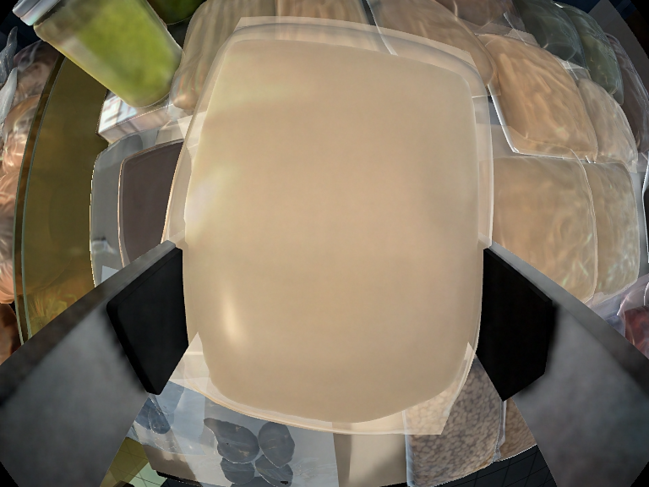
distance from camera to the tan food pack seen at (541, 90):
0.138 metres
closest between the cream vacuum-sealed bag seen at (333, 146) and the dark green food pack seen at (542, 32):
the cream vacuum-sealed bag
the surface at (72, 340) depth value:
0.025 metres
